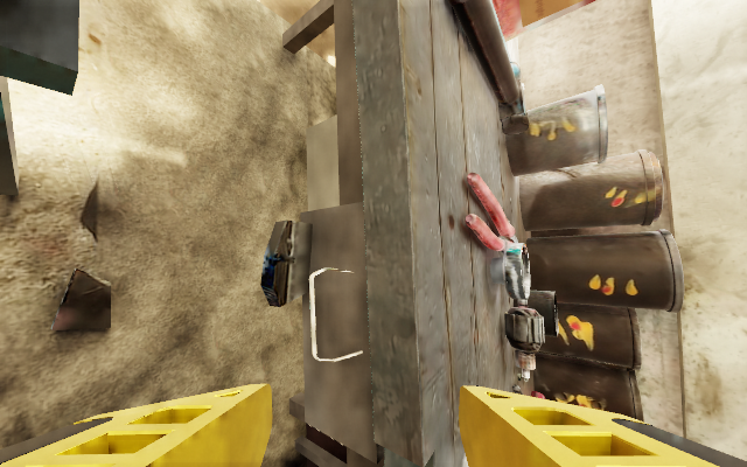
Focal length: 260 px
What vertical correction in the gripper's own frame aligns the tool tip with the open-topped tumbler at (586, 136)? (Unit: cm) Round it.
up 16 centimetres

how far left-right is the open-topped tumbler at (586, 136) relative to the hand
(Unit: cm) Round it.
right 28 centimetres

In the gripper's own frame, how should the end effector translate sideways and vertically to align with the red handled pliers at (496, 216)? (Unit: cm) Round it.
right 13 centimetres, then up 6 centimetres

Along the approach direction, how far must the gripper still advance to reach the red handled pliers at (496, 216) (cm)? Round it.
20 centimetres

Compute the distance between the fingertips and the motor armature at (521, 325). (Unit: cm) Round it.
27 centimetres

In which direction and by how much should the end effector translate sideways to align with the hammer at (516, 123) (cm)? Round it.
right 19 centimetres

